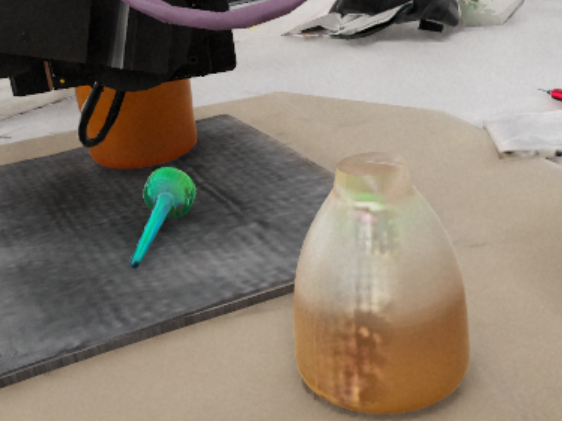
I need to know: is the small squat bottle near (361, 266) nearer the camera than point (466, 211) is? Yes.
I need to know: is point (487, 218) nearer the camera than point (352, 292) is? No.
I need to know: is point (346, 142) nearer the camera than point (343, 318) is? No.
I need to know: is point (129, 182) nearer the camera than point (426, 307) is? No.
